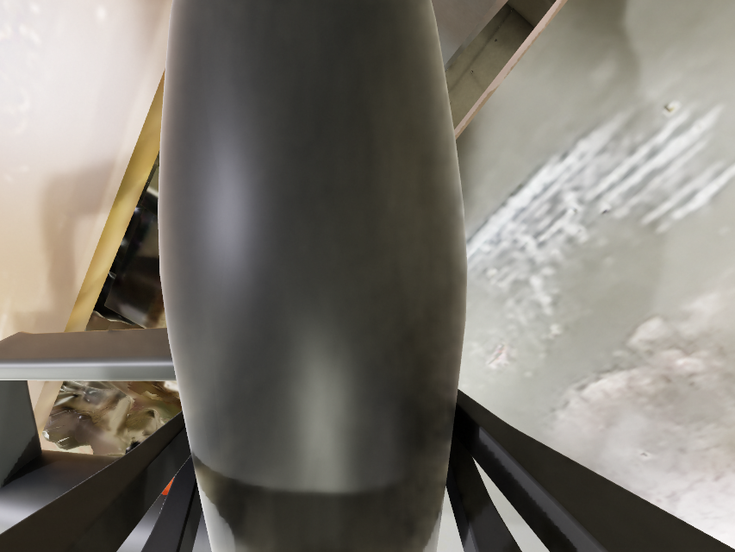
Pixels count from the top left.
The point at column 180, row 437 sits 3 inches from the camera.
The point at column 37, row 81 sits 5 inches from the camera.
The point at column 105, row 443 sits 30 inches from the camera.
